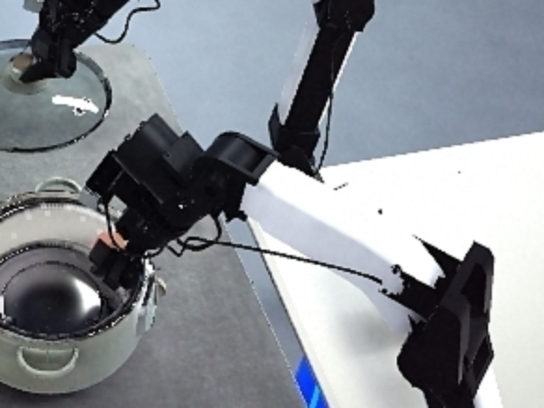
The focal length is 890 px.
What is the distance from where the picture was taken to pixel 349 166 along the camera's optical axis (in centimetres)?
148.0

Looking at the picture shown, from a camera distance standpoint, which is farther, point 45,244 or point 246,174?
point 45,244

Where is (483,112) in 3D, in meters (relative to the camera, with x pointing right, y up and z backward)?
(0.653, 0.287, -2.895)

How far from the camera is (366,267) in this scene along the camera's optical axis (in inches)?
31.80

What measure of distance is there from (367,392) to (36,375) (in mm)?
451

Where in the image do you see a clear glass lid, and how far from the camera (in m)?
(53, 110), 1.161 m

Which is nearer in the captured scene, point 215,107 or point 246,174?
point 246,174

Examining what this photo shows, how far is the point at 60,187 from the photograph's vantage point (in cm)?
133.6

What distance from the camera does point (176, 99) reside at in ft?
8.707

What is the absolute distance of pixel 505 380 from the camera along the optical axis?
1256 mm

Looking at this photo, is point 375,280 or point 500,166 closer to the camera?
point 375,280

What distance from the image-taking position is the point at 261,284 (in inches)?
88.83

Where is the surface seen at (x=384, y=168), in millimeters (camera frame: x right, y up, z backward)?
(181, 58, -1490)

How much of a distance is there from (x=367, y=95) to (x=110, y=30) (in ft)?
2.762

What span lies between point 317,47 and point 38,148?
388mm

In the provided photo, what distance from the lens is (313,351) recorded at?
1.234 meters

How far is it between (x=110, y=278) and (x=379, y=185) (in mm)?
656

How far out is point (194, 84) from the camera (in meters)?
2.716
